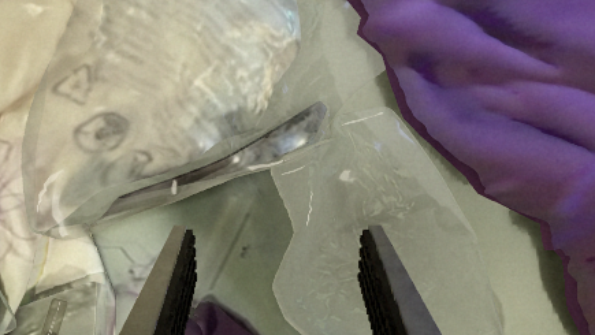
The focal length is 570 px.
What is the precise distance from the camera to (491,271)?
12.72 inches

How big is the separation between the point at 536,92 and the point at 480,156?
3.8 centimetres

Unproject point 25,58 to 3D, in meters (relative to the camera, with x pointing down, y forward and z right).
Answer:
(-0.058, 0.297, -0.143)

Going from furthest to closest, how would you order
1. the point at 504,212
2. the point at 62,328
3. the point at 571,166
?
the point at 504,212, the point at 62,328, the point at 571,166

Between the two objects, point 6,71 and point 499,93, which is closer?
point 499,93

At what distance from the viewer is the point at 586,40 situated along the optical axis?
0.260 m

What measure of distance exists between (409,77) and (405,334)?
0.566 ft

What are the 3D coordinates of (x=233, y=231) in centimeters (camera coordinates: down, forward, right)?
(3.8, 33.7, -3.8)

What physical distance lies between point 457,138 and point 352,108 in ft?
0.265

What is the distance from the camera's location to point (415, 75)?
11.29 inches

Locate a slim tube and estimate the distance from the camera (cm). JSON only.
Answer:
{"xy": [52, 326], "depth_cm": 29.7}

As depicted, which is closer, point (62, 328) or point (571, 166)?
point (571, 166)

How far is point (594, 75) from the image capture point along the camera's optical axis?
0.861 ft

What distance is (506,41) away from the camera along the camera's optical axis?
275mm

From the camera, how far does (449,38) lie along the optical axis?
10.91 inches

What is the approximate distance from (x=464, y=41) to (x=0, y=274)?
27.1 centimetres

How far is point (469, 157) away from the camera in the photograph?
0.282m

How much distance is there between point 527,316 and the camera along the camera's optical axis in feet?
1.041
